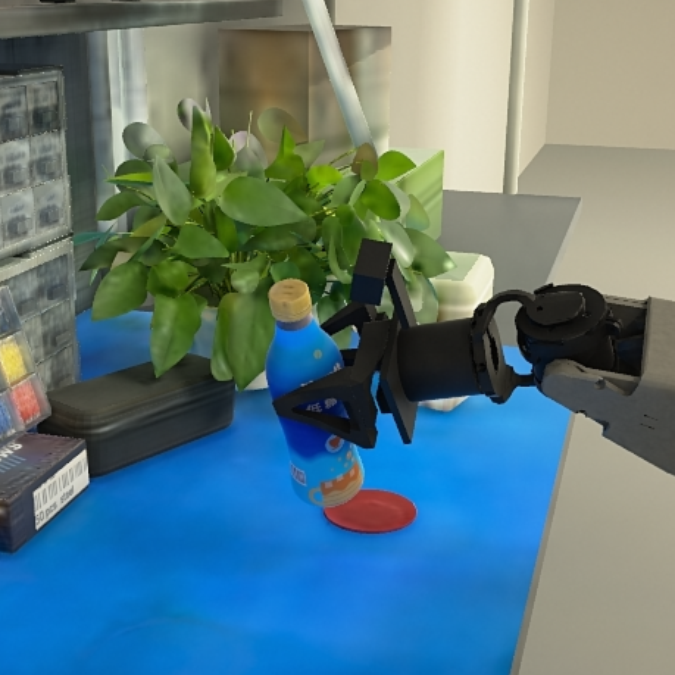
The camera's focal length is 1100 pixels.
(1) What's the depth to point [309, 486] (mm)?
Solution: 892
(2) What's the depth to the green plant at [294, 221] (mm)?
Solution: 1169
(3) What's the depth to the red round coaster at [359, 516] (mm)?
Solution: 1009
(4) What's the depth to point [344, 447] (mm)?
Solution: 878
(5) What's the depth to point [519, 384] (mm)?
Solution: 826
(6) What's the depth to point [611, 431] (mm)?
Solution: 767
